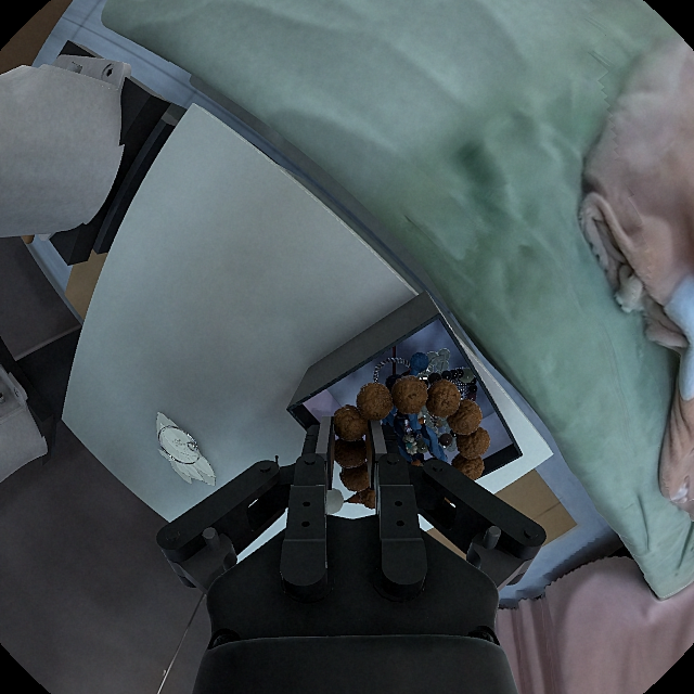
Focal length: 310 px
I'd like the distance from the camera to the brown bead bracelet at x=457, y=411. (in mm)
Answer: 154
Work out how far the spot at x=484, y=407 is from the camera's viewpoint. (in mm)
Answer: 227
how far away is the spot at x=216, y=216 from the camera in this shot
(in mm)
Answer: 201
What distance is the spot at x=265, y=305 from the camera at, in mm?
Answer: 222
